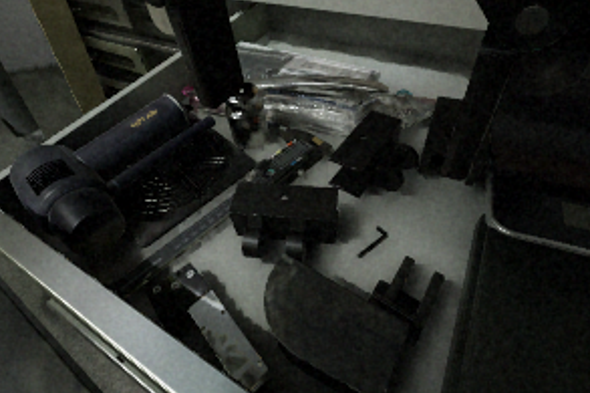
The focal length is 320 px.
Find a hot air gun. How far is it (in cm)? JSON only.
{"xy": [85, 214], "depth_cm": 22.8}
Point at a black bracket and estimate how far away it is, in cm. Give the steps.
Position in the image: (297, 224)
Endpoints: (229, 218), (336, 225)
Size in the image = √((336 - 229)² + (225 - 218)²) = 107 px
Actual size ≈ 8.0 cm
Depth = focal length × actual size / size in the image = 320 × 8.0 / 107 = 23.9 cm
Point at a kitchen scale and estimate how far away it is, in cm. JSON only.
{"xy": [582, 176], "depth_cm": 22.6}
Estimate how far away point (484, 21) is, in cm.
29.4
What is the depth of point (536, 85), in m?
0.067
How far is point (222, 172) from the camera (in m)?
0.312
